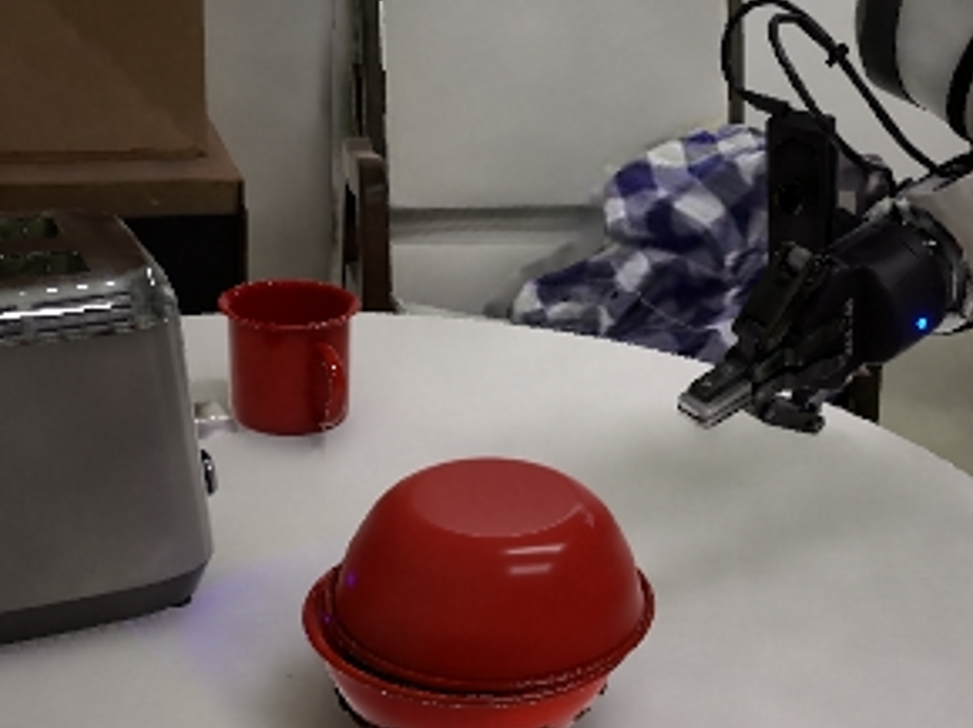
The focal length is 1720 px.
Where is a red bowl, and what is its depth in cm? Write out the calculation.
Pixel: (555, 561)
Opposite edges: (328, 575), (643, 575)
Apparent size = 643 - 328 = 315 px
Actual size ≈ 15.9 cm
Distance = focal length * actual size / apparent size = 1720 * 15.9 / 315 = 86.8 cm
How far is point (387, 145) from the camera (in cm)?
195.8
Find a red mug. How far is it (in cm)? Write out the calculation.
Pixel: (280, 317)
Opposite edges: (228, 357), (352, 357)
Apparent size = 352 - 228 = 124 px
Actual size ≈ 8.1 cm
Distance = focal length * actual size / apparent size = 1720 * 8.1 / 124 = 112.4 cm
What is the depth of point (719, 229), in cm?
196.9
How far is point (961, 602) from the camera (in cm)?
101.6
